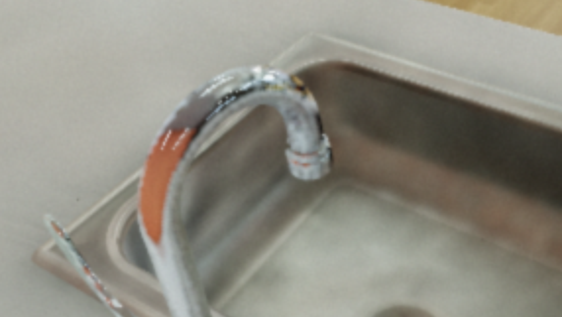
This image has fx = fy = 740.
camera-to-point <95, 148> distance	27.1 inches
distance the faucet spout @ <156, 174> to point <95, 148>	15.9 inches
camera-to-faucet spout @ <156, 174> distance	11.8 inches
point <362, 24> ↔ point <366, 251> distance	9.8 inches
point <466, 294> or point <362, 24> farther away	Point <362, 24>
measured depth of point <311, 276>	27.0 inches
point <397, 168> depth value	29.7 inches
